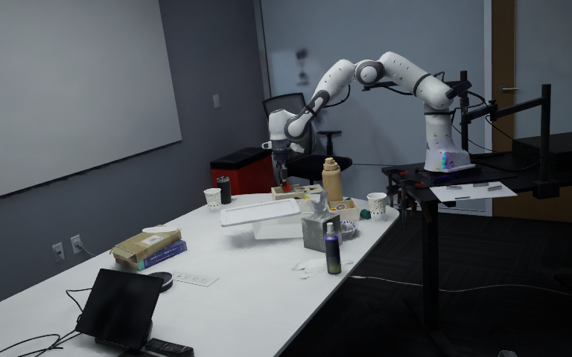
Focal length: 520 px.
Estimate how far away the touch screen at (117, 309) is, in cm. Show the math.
Physical size ≈ 21.9 cm
Opposite edges: (109, 345), (127, 272)
Size in pixels = √((127 - 109)² + (345 - 272)²) = 75 px
Depth = focal length · physical size / size in pixels = 520 · 21.9 / 75 = 151.8 cm
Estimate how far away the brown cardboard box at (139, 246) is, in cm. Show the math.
Physical size ≈ 25.1 cm
Opposite edges: (117, 258), (171, 231)
Size in pixels = √((171 - 117)² + (258 - 231)²) = 60 px
Depth = focal length · physical size / size in pixels = 520 · 25.1 / 60 = 217.5 cm
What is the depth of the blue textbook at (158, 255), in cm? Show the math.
Physical size ≈ 26.4 cm
Opposite edges: (124, 265), (186, 247)
Size in pixels = √((186 - 124)² + (265 - 247)²) = 65 px
Depth = focal length · physical size / size in pixels = 520 · 26.4 / 65 = 211.2 cm
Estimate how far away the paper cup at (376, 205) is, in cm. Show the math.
Physical size ≈ 13.4 cm
Opposite edges: (376, 192), (376, 221)
Size in pixels = 221 - 192 = 29 px
Depth = focal length · physical size / size in pixels = 520 · 13.4 / 29 = 240.3 cm
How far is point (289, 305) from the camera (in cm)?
167.2
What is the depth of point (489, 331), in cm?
261.1
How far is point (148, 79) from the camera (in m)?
3.643
